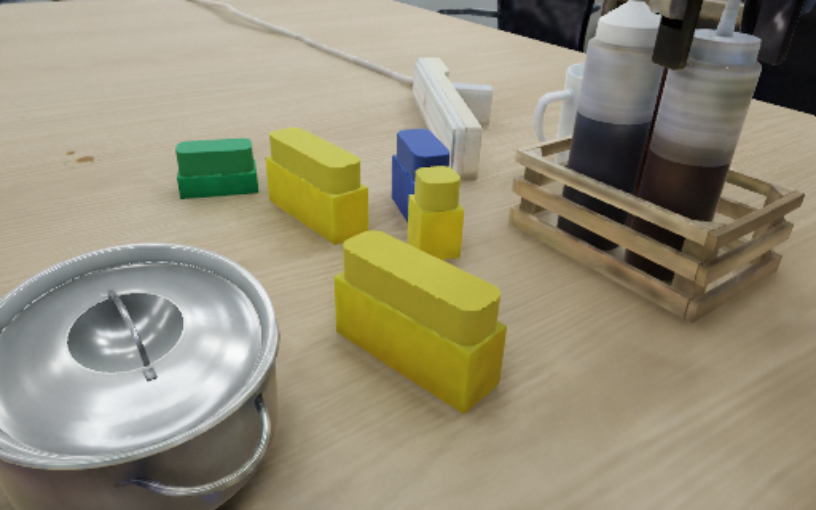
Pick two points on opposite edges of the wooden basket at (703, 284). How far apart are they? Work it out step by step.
True size ≈ 19.0 cm
Opposite edges: (513, 179), (779, 267)
Size in pixels = √((779 - 513)² + (267 - 179)²) = 280 px
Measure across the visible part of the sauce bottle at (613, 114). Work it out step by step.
True size ≈ 4.8 cm
Opposite edges: (576, 107), (650, 122)
Size in pixels = √((650 - 576)² + (122 - 107)²) = 76 px
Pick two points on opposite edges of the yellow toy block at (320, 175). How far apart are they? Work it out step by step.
True size ≈ 6.4 cm
Opposite edges: (299, 219), (336, 146)
Size in pixels = √((336 - 299)² + (219 - 146)²) = 82 px
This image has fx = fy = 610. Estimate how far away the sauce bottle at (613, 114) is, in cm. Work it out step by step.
Distance = focal length · true size / size in pixels = 610 · 4.8 / 76 = 38.5 cm
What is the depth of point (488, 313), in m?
0.286
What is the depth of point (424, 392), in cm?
31.5
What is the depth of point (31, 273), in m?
0.400
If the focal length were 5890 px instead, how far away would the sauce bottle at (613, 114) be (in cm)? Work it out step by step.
Distance = focal length · true size / size in pixels = 5890 · 4.8 / 76 = 372.0 cm
